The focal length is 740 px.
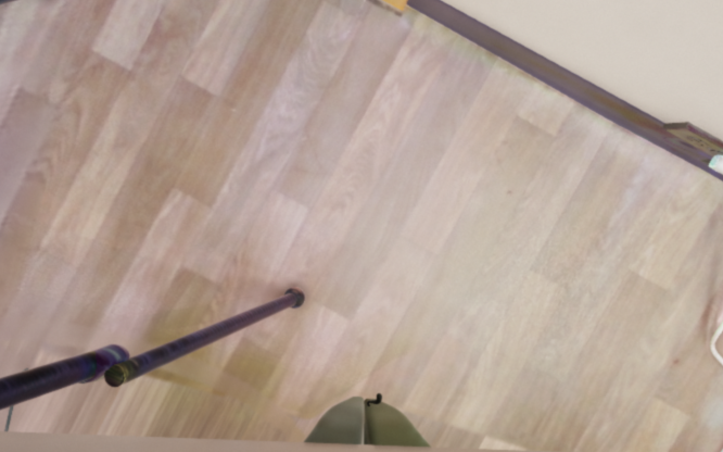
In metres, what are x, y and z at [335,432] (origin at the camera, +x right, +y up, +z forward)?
(-0.005, -0.044, 0.159)

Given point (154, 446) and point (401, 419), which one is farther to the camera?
point (401, 419)

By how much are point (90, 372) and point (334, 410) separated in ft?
1.76

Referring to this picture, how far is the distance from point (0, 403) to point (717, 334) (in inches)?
39.19

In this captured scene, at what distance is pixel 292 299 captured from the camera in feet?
3.57

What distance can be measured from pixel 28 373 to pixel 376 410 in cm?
49.6

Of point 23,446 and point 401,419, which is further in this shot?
point 401,419

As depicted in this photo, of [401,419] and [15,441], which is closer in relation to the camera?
[15,441]

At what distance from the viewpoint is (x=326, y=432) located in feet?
0.52

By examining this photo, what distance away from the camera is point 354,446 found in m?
0.03

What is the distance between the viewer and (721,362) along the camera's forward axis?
1.15 m

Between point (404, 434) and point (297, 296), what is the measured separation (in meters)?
0.95

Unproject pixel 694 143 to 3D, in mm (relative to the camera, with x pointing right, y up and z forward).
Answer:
(449, 111, 1003)

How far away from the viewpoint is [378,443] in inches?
6.13

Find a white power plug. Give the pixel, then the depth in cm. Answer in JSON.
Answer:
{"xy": [714, 163], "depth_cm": 97.5}

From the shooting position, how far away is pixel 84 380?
2.140 ft

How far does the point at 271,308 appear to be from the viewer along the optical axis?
100.9 centimetres

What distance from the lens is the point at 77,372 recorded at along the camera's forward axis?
24.85 inches
